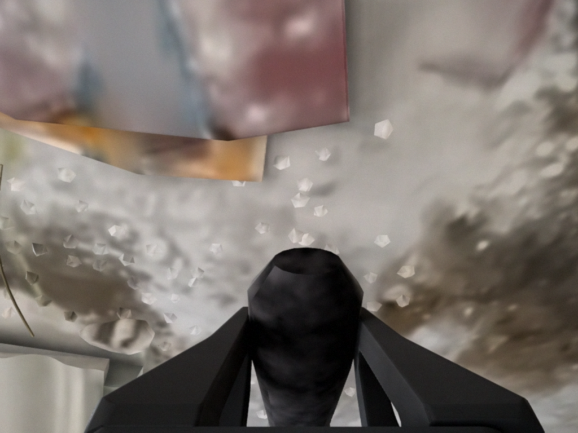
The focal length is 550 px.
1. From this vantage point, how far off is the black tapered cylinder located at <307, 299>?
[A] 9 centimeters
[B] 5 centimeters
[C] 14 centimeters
[C]
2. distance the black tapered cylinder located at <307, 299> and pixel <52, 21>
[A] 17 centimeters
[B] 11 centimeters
[B]
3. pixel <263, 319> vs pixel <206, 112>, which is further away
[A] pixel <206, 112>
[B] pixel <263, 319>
[A]
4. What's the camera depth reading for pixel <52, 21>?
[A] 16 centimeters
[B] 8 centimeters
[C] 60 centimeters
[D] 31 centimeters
[A]
